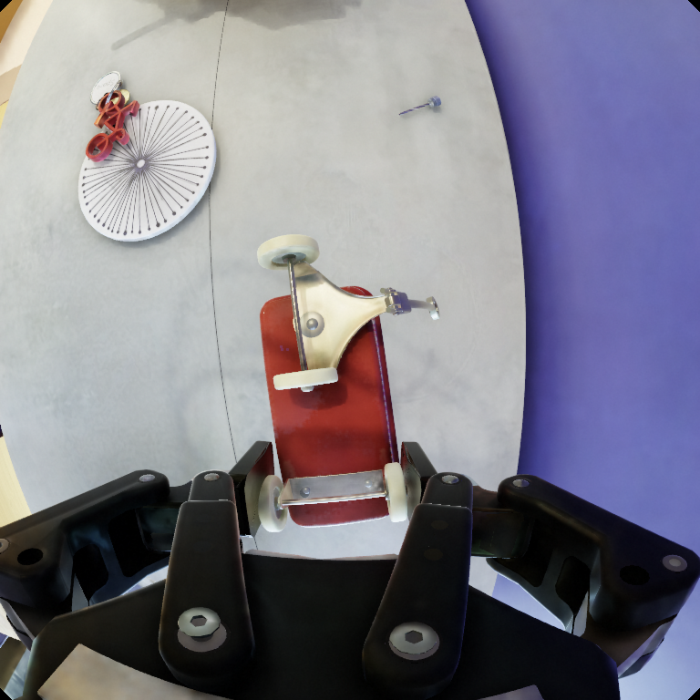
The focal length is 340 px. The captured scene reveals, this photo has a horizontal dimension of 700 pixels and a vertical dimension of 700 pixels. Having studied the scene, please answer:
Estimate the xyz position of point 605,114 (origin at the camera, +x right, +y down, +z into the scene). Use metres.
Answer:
(0.158, -0.146, 0.128)

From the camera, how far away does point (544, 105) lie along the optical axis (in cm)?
17.5

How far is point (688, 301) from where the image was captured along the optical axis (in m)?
0.109

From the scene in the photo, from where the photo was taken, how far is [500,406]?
24.0 centimetres

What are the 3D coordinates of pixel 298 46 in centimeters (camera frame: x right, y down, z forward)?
(-3.9, -22.8, 17.7)

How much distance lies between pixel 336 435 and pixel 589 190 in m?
0.217

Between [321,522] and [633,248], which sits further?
[633,248]

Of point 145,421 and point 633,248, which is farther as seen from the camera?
point 145,421

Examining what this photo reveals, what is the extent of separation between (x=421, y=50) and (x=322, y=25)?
83 mm

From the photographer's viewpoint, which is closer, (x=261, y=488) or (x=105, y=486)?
(x=105, y=486)

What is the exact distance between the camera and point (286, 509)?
114mm

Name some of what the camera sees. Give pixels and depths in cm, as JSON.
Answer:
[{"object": "red trinket", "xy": [119, 97], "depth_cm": 14.6}, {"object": "red toy trailer", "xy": [363, 467], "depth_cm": 12.1}, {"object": "white coaster", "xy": [160, 169], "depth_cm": 16.8}]

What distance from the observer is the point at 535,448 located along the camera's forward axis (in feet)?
0.856

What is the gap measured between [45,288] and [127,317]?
0.080m

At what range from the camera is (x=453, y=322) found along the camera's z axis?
0.224m

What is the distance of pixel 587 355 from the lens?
0.638ft

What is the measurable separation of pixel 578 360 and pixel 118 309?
32.0cm

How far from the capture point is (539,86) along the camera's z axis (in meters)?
0.171
